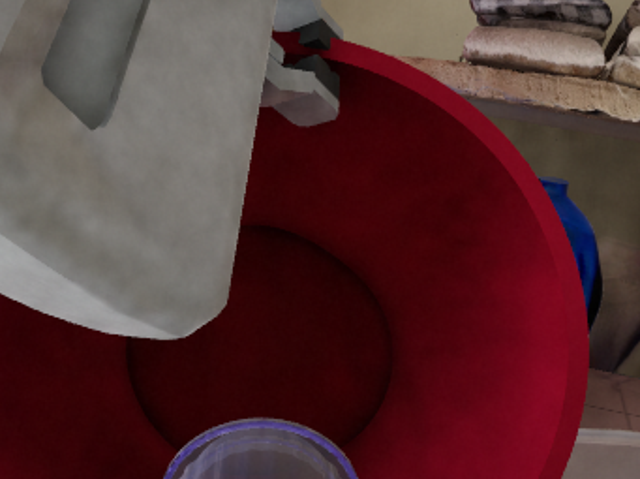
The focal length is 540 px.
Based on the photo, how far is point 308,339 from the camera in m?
0.322

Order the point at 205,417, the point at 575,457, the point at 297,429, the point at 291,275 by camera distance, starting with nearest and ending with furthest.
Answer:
the point at 297,429, the point at 205,417, the point at 291,275, the point at 575,457

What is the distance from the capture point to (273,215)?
0.314m

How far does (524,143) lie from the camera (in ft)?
2.760

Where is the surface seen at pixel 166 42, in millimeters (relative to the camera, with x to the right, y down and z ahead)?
(-30, -39, 99)

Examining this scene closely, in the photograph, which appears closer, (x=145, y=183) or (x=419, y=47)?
(x=145, y=183)

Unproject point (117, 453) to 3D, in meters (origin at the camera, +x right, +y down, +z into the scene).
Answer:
(-0.091, 0.103, 0.228)

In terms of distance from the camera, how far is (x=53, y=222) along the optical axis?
0.232 feet

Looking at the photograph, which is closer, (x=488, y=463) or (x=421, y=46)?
(x=488, y=463)

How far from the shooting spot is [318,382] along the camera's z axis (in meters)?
0.318

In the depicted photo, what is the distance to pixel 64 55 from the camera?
81mm

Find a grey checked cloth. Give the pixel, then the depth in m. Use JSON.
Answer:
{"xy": [511, 4], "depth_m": 0.519}

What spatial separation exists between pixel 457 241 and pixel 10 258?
18.3 cm

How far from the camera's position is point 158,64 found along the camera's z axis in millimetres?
97

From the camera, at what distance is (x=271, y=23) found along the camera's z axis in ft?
0.429

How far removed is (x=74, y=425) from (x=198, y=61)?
172mm

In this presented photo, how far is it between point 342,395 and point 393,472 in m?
0.081

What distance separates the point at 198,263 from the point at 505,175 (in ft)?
0.387
